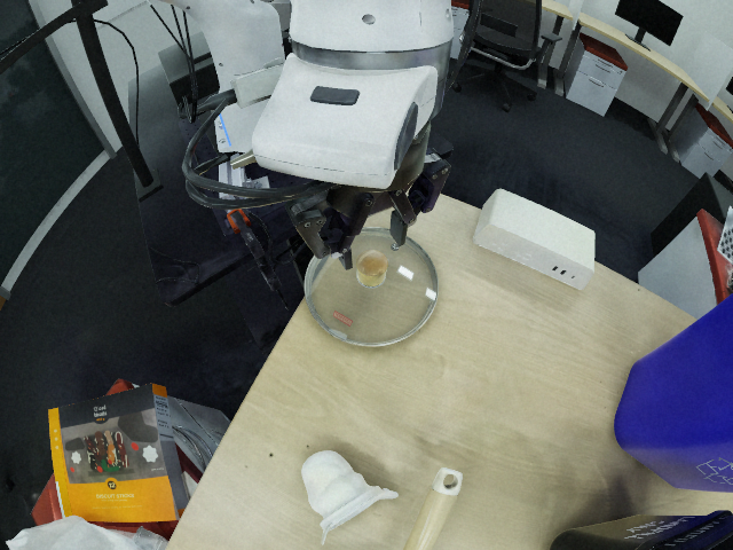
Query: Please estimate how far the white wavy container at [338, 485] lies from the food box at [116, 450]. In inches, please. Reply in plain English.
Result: Estimated: 19.2 inches.
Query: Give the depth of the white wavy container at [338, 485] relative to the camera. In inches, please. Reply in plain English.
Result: About 9.6 inches from the camera.
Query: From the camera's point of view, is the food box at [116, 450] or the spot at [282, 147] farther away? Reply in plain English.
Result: The farther one is the food box at [116, 450].
